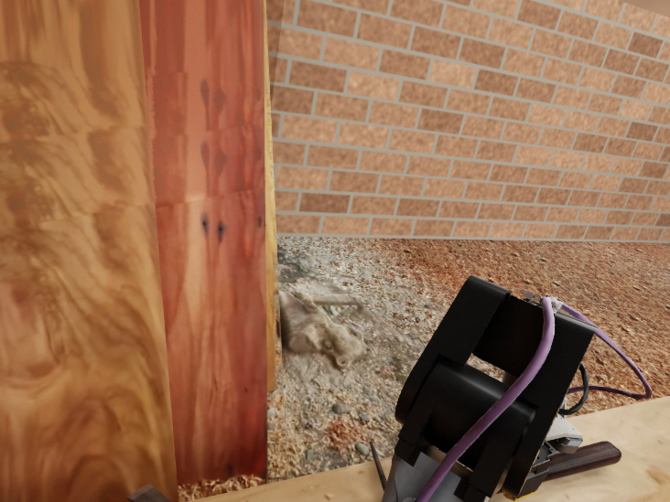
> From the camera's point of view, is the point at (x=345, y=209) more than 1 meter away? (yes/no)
yes
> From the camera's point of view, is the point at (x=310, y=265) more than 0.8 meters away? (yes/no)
yes
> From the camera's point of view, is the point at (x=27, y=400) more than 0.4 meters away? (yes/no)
yes
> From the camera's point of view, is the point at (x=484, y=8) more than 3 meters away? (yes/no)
no
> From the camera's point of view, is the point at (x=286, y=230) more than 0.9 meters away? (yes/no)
yes
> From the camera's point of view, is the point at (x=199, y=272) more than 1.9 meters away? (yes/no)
no
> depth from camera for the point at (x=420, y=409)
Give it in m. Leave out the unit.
0.32
